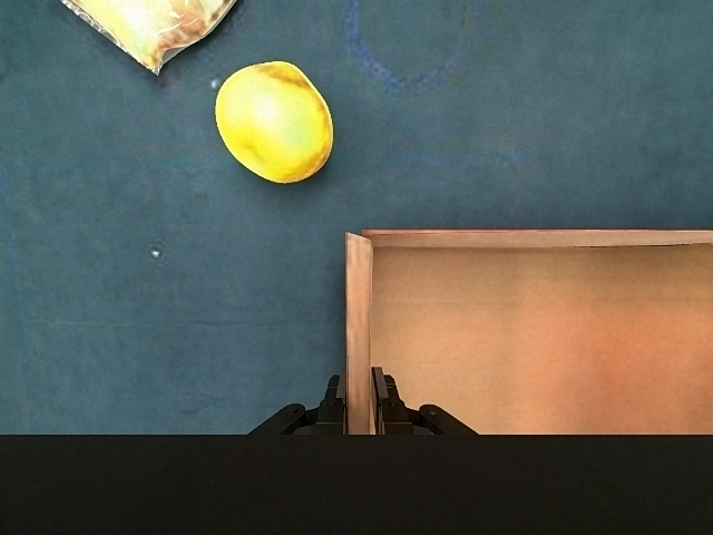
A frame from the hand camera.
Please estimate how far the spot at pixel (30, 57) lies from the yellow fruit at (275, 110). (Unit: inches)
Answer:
9.3 inches
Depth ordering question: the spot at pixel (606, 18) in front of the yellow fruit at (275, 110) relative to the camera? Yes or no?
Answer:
no
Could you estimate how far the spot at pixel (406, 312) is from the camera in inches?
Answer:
9.3 inches
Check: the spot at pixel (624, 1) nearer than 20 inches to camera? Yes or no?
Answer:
yes
